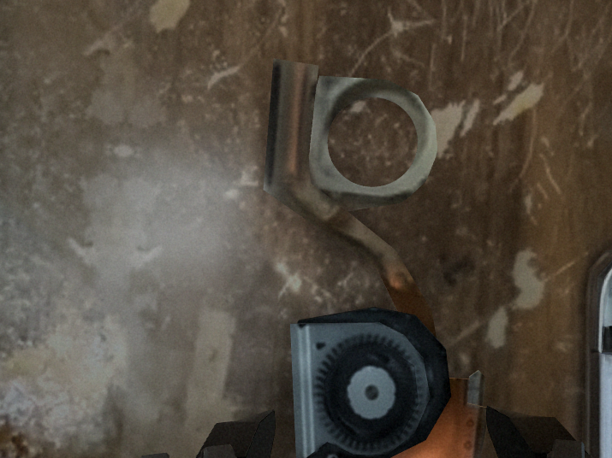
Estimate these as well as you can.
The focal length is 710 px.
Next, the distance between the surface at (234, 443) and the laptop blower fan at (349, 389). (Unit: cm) 7.8
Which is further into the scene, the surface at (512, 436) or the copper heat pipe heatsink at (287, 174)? copper heat pipe heatsink at (287, 174)
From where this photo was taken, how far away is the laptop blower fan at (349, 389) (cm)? 24.7
